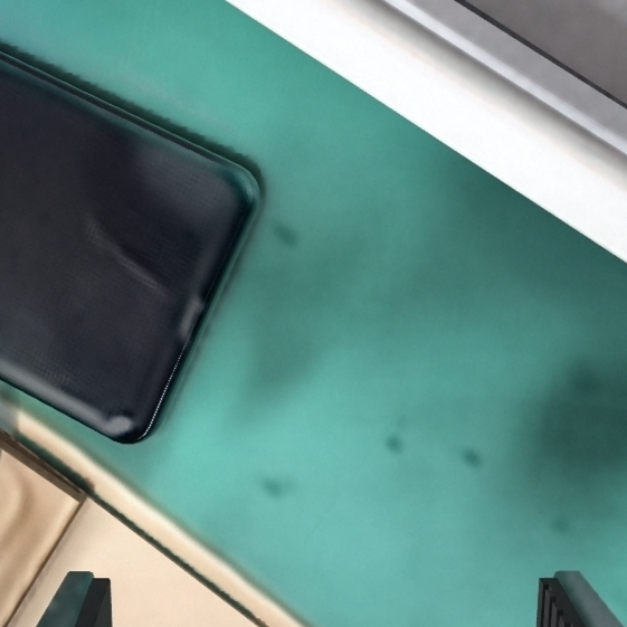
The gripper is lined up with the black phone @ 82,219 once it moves six centimetres to the left and six centimetres up.
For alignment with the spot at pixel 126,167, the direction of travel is left.
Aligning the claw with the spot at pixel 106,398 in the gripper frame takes five centimetres to the left and one centimetre up.
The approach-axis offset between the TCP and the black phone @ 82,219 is eight centimetres.
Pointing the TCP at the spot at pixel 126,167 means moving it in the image up.
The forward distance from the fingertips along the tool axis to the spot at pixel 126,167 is eight centimetres.
